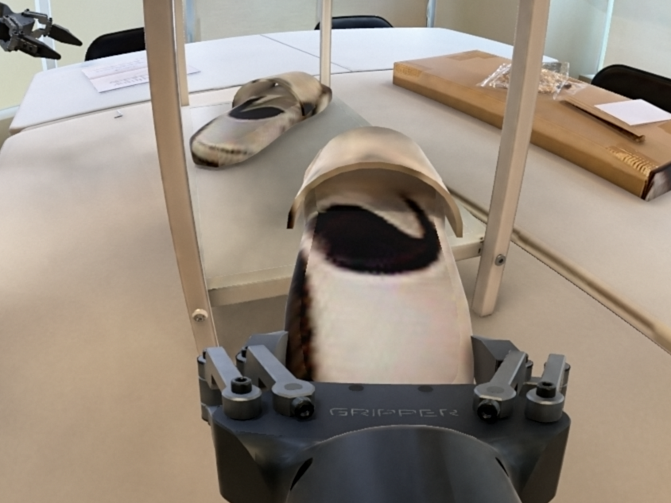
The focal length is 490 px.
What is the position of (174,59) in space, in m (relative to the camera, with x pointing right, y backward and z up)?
(-0.087, -0.236, 0.101)

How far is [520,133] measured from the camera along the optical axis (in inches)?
12.76

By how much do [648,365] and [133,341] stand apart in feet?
1.47

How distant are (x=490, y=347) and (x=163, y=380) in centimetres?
27.2

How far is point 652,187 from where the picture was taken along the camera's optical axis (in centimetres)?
61.8

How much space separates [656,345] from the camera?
1.228 feet

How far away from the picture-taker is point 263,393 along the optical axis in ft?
0.43

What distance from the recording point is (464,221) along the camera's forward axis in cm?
42.0

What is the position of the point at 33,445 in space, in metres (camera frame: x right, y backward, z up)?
(-0.225, -0.293, -0.143)

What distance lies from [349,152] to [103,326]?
0.901 feet

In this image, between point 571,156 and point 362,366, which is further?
point 571,156

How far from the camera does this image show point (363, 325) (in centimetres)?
21.3

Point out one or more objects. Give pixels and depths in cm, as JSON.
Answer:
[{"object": "slipper", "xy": [393, 206], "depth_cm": 31.2}, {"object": "white printed paper", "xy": [135, 72], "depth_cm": 130.1}, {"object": "white paper slip", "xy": [638, 111], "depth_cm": 79.7}]

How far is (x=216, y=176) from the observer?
1.656 ft

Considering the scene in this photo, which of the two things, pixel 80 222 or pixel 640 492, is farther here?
pixel 80 222

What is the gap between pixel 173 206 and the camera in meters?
0.28

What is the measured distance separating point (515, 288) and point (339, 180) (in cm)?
22.2

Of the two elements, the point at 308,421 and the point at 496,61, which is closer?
the point at 308,421
